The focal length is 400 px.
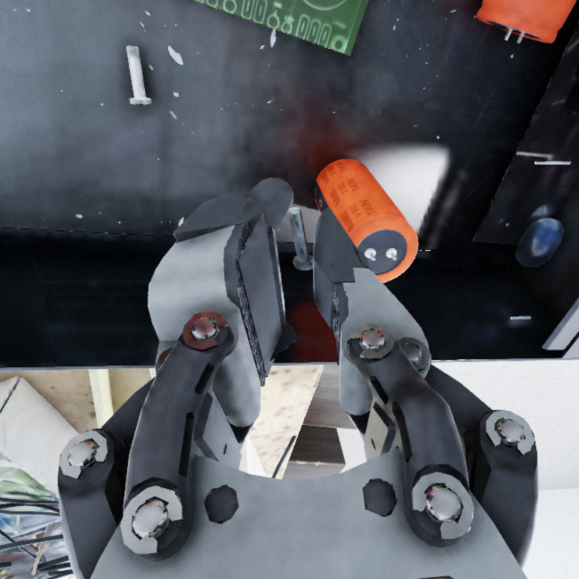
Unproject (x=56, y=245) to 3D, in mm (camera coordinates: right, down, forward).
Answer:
(-131, -24, 231)

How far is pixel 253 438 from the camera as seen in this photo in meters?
0.388

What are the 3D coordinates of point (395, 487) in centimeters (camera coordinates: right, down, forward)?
(1.8, 3.3, 6.5)

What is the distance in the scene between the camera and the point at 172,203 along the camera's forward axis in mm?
226

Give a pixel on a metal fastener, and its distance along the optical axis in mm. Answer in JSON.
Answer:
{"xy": [303, 263], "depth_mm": 132}

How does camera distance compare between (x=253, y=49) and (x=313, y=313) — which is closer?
(x=253, y=49)

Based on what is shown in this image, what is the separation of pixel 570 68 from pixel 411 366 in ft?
0.701

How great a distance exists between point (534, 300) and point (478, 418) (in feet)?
0.735

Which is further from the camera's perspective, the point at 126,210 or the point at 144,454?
the point at 126,210

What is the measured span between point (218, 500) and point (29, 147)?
203 mm

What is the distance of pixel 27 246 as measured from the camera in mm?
229

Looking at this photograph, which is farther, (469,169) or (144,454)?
(469,169)

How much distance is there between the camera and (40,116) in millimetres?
192

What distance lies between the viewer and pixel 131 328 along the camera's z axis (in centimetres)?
19.5

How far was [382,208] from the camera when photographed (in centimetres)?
17.5

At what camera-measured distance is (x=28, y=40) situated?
17.4cm

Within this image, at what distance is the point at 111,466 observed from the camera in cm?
7.8

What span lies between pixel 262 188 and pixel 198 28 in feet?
0.421
